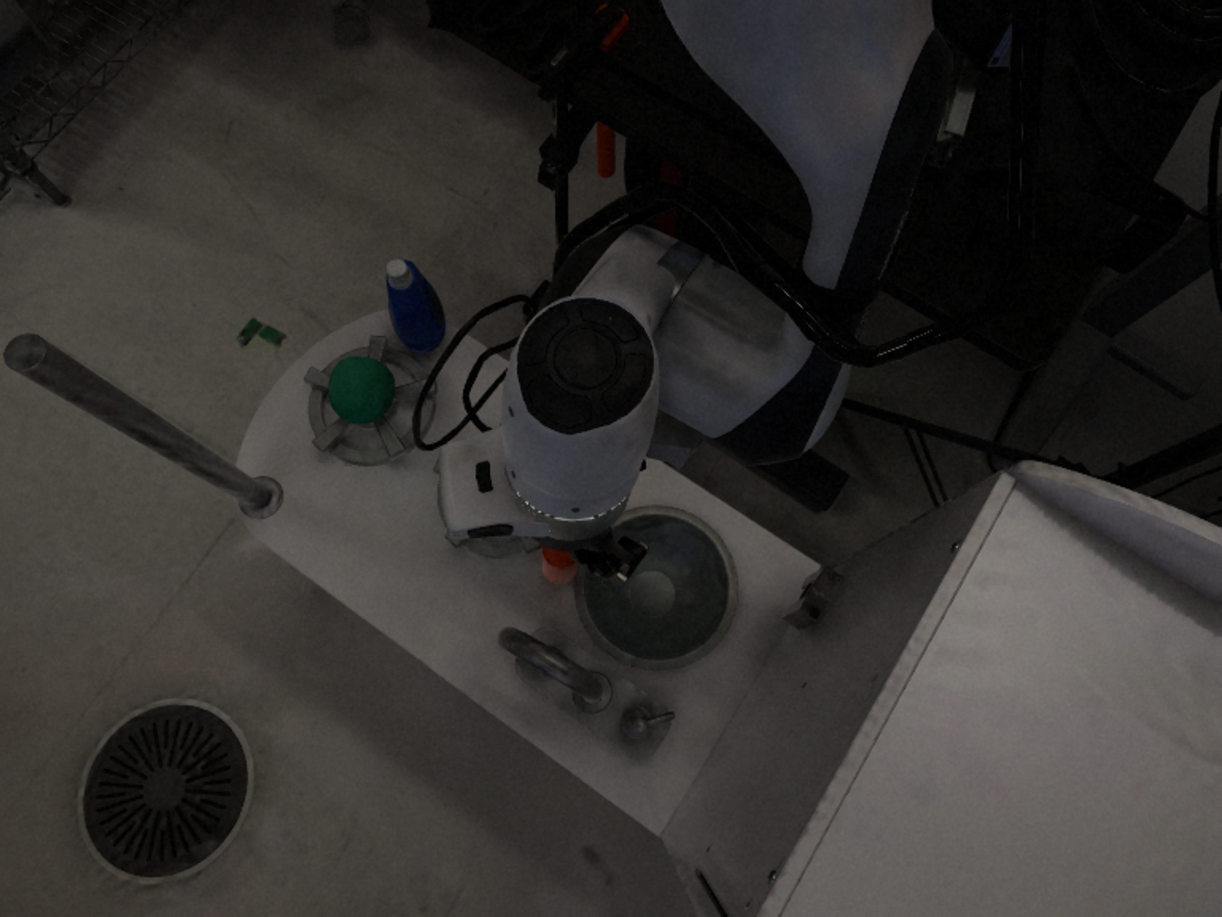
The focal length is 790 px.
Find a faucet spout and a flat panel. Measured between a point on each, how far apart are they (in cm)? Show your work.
Faucet spout: at (551, 659), depth ~ 60.9 cm
Flat panel: at (1082, 494), depth ~ 40.9 cm
Difference across the image ~ 32.0 cm
Depth difference = 60.9 - 40.9 = 20.0 cm
Total distance = sqrt(difference across the image**2 + depth difference**2) = sqrt(32.0**2 + 20.0**2) = 37.7 cm
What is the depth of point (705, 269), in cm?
45.9
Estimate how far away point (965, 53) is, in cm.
58.6
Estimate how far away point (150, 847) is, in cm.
111.5
